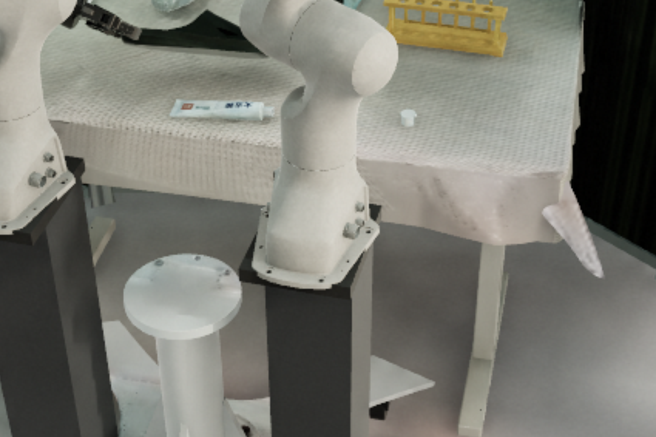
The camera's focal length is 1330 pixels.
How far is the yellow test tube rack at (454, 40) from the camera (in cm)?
251.6
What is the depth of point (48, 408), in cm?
237.5
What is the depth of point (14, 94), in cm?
200.1
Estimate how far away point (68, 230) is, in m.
2.20
